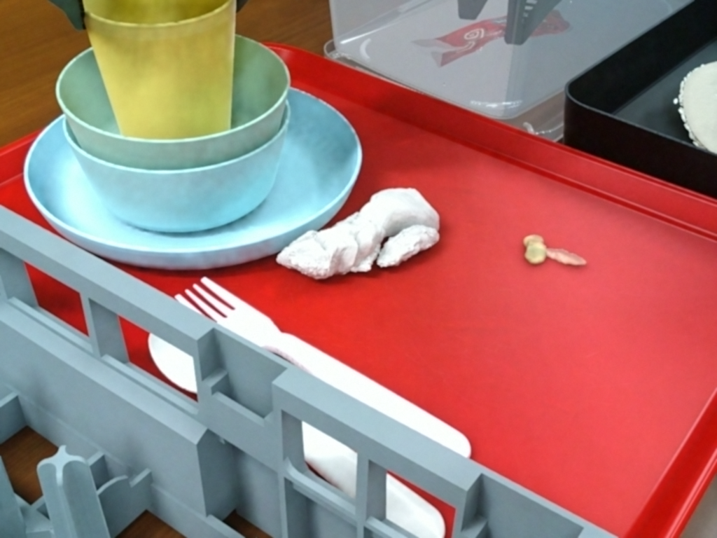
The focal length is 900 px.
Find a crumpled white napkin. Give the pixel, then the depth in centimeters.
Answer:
(394, 211), 46.0 centimeters

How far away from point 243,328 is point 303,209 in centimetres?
10.1

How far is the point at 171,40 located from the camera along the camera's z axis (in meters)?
0.422

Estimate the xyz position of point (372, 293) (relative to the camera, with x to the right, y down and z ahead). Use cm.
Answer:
(0.7, 1.2, 44.9)

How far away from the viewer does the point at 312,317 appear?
43.4 cm

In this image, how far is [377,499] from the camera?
27.1 cm

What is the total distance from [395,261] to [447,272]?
0.029 m

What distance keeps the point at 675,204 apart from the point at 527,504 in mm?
314

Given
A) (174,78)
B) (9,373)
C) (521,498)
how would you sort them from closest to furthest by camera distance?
(521,498) → (9,373) → (174,78)

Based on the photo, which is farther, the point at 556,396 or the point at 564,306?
the point at 564,306

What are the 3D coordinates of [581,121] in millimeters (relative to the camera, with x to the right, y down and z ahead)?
(131, -86, 530)

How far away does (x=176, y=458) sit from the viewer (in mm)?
313

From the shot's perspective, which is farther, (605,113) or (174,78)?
(605,113)

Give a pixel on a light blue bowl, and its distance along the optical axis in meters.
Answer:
[216, 205], 0.462 meters

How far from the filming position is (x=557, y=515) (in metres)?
0.229

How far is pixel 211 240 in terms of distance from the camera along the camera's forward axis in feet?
1.560

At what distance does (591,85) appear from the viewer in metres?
0.567

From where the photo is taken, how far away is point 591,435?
379 millimetres

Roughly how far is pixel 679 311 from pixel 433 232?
0.127 meters
